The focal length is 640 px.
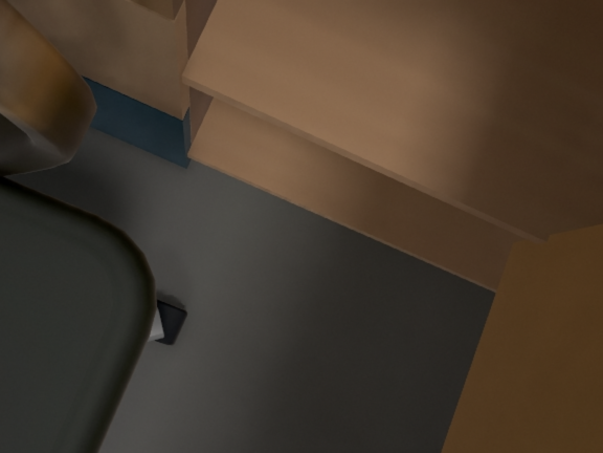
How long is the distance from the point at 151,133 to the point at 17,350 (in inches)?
14.52

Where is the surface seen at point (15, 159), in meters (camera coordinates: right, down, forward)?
(-0.204, -0.047, 0.462)

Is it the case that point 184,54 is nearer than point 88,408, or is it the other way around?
point 88,408

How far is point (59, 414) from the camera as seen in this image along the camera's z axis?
1.460 feet

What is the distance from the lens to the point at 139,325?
470mm

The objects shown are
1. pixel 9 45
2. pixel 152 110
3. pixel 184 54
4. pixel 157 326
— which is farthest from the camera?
pixel 157 326

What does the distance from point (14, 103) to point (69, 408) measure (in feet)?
0.71

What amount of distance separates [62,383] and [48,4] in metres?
0.28

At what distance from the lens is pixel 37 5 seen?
500 millimetres

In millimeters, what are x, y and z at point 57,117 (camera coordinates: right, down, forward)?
(-142, -63, 374)

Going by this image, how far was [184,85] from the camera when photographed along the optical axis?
22.53 inches

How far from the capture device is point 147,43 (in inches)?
19.02

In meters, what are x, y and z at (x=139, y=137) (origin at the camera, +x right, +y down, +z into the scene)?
(-0.203, -0.110, 0.806)

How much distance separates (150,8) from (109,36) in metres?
0.09

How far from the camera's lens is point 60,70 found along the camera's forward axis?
36.3cm

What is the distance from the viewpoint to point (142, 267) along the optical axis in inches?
18.91

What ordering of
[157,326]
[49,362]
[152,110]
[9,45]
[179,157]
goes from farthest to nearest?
[179,157] > [157,326] > [152,110] > [49,362] > [9,45]

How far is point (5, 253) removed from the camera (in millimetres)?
453

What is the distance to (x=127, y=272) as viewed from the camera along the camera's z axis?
46.8cm

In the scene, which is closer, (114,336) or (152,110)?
(114,336)

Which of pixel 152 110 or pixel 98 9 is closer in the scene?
pixel 98 9

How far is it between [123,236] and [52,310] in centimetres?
7.2

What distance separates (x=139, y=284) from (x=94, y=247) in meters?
0.04
